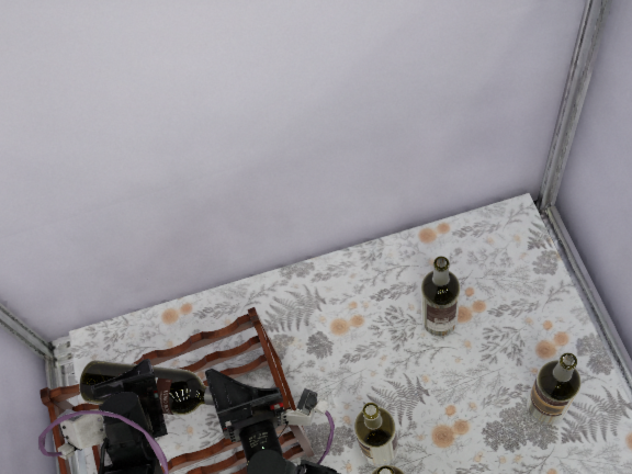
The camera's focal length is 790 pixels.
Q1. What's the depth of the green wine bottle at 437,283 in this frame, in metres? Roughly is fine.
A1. 1.5 m

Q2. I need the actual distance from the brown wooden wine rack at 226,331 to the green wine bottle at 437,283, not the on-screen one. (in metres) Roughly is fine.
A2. 0.4 m

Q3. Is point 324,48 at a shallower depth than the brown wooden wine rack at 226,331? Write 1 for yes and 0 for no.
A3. 1

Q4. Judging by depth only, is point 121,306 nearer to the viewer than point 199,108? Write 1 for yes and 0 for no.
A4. 0

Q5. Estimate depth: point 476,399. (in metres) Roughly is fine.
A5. 1.6 m

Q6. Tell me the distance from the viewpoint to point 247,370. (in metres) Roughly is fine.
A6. 1.7 m

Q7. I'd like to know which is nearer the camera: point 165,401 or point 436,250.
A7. point 165,401

